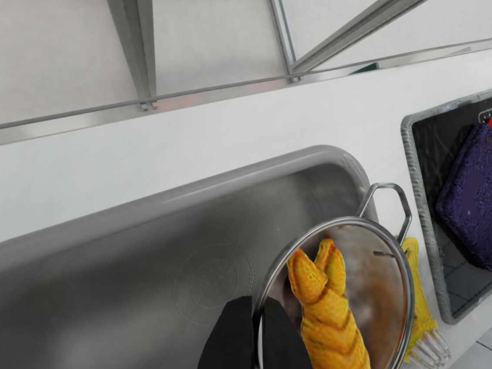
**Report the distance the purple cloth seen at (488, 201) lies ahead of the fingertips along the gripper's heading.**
I'd say 10.3 cm.

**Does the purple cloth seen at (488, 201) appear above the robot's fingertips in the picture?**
Yes.

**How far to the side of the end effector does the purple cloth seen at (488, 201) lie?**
Roughly 21.6 cm right.

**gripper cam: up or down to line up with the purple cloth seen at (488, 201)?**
In the picture, up.

